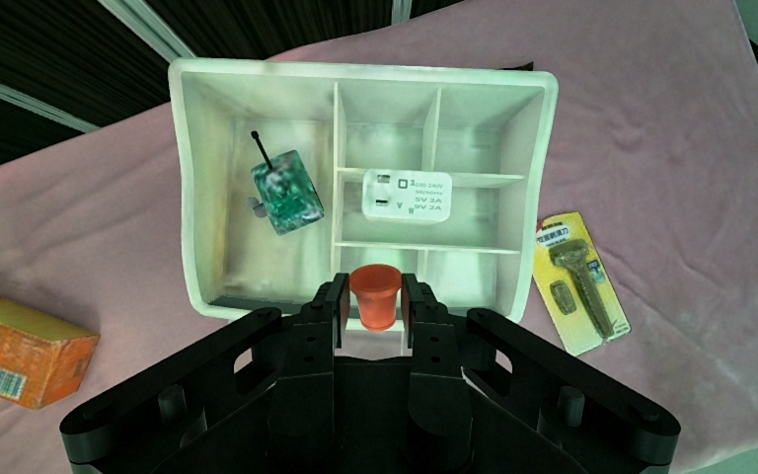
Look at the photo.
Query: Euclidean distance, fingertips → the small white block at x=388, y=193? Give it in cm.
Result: 5.5
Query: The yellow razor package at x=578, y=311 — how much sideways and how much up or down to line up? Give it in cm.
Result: 27.6 to the right, then 12.5 down
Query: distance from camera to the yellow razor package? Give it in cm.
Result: 39.5
